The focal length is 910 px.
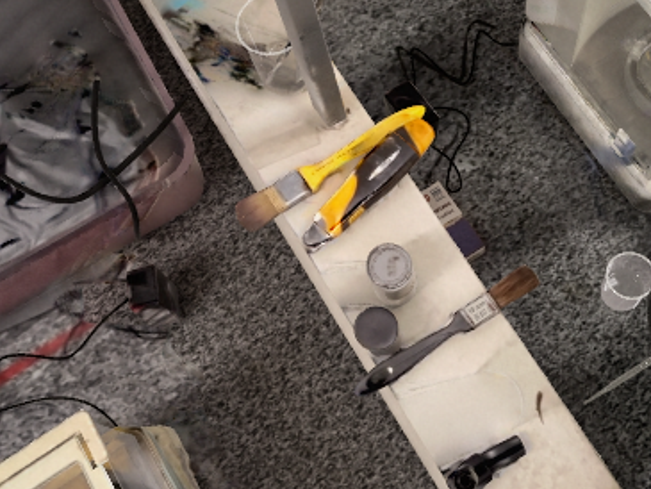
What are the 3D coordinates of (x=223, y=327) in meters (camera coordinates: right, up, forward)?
(-0.119, -0.097, 1.078)

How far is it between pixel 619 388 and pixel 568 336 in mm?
78

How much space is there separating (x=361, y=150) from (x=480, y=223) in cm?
27.0

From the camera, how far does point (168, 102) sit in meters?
1.05

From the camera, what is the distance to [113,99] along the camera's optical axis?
1053 mm

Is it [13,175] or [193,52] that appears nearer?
[193,52]

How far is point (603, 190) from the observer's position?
3.479 ft

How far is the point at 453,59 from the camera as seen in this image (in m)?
1.14

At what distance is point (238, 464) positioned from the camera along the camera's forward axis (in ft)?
3.37

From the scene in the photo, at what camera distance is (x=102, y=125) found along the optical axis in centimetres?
104.1

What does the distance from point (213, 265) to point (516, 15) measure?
1.624 ft

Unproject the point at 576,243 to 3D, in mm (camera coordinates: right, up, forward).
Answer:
(291, 1, 1046)

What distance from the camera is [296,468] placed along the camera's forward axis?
1.02 metres

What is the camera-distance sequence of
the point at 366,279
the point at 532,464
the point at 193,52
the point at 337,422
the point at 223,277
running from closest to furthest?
the point at 532,464 → the point at 366,279 → the point at 193,52 → the point at 337,422 → the point at 223,277

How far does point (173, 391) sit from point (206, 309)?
0.331 ft

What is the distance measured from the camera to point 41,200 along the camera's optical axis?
102.4 centimetres

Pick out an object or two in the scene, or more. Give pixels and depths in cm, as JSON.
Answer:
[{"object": "yellow handled paintbrush", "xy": [259, 204], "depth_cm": 85.3}, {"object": "black adapter", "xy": [148, 304], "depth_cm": 101.1}, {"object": "dark handled paintbrush", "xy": [478, 316], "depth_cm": 79.1}, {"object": "utility knife", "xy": [359, 195], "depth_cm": 82.8}, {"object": "small clear beaker", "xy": [625, 290], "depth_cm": 100.4}]

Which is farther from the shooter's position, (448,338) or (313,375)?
(313,375)
